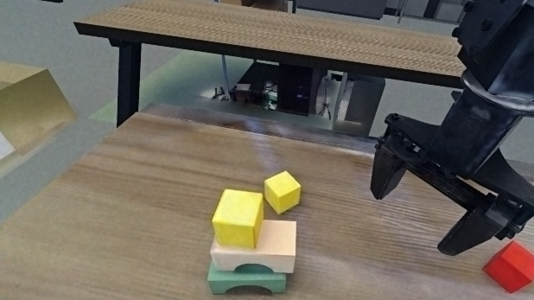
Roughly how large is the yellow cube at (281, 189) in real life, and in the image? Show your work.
True size ≈ 4.1 cm
Edges: (273, 175), (291, 207)
Apparent size = sqrt((291 - 273)^2 + (207 - 175)^2) = 37 px
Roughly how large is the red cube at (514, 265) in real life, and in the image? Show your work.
True size ≈ 4.2 cm
Edges: (499, 284), (527, 251)
Apparent size = sqrt((527 - 499)^2 + (284 - 251)^2) = 43 px
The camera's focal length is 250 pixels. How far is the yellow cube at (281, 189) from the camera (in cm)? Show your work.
Depth = focal length * true size / apparent size = 250 * 4.1 / 37 = 27.7 cm
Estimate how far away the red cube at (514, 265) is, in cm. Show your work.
Depth = focal length * true size / apparent size = 250 * 4.2 / 43 = 24.4 cm
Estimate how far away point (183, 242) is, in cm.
25.0
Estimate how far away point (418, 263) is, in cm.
25.7
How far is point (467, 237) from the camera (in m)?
0.160
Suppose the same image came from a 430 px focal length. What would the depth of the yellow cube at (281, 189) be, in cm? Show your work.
Depth = focal length * true size / apparent size = 430 * 4.1 / 37 = 47.6 cm
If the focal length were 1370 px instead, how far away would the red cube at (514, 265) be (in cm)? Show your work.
Depth = focal length * true size / apparent size = 1370 * 4.2 / 43 = 133.8 cm
